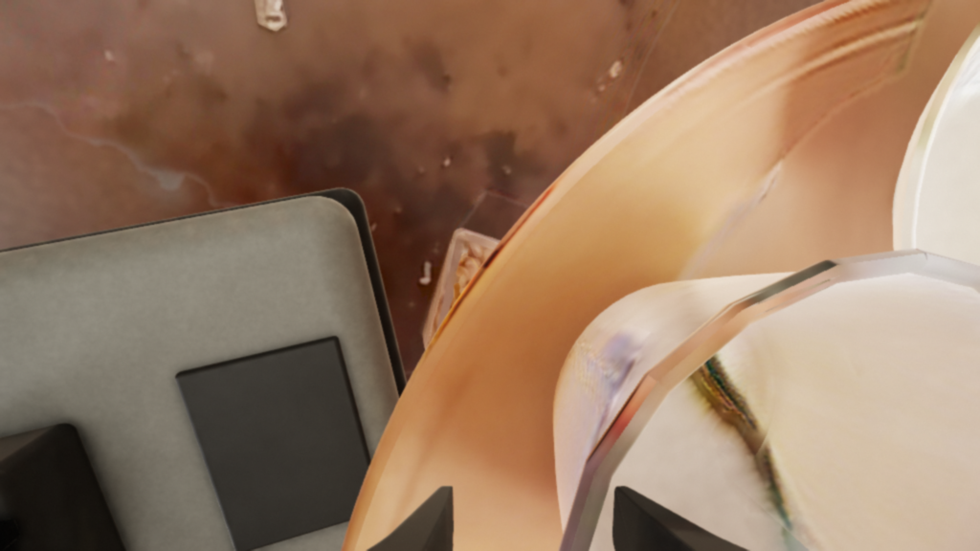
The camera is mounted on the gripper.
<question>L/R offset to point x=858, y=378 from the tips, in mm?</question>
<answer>109 mm right</answer>
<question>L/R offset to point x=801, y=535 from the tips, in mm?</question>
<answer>96 mm right</answer>
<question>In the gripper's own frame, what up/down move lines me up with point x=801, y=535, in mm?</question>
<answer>40 mm down</answer>
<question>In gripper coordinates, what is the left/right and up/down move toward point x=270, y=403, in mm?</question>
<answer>223 mm left, 122 mm down</answer>
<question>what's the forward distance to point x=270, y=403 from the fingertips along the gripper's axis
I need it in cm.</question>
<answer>31 cm</answer>
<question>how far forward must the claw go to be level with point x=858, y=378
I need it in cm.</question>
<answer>4 cm</answer>
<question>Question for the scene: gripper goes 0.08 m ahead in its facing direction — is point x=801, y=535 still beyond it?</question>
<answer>no</answer>
